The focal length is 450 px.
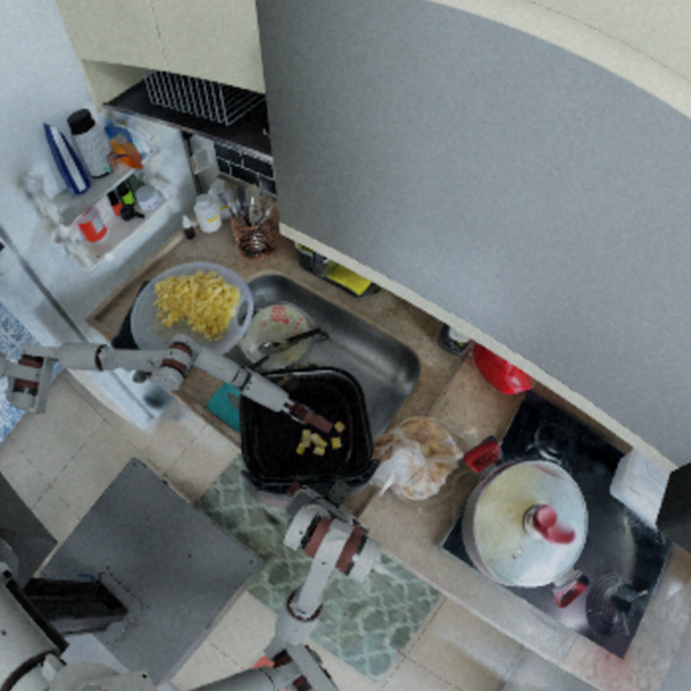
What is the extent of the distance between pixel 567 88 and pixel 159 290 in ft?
3.55

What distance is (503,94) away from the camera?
11.30 inches

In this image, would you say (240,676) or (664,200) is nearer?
(664,200)

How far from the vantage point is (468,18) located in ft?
0.83

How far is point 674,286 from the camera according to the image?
0.31 m

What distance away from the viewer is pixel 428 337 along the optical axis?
43.94 inches

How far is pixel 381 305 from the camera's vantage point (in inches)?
45.50

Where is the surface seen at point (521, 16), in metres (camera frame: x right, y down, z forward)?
(0.139, -0.248, 0.263)

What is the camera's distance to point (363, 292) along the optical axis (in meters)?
1.13

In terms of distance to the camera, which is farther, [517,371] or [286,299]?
[286,299]

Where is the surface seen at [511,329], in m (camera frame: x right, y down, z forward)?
(0.184, -0.019, 0.477)

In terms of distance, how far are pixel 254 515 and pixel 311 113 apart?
5.151 feet

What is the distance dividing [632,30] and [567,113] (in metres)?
0.12

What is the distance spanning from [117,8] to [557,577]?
1209 millimetres

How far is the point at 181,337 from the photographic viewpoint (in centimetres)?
74.3

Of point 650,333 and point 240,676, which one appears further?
point 240,676

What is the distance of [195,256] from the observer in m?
1.22
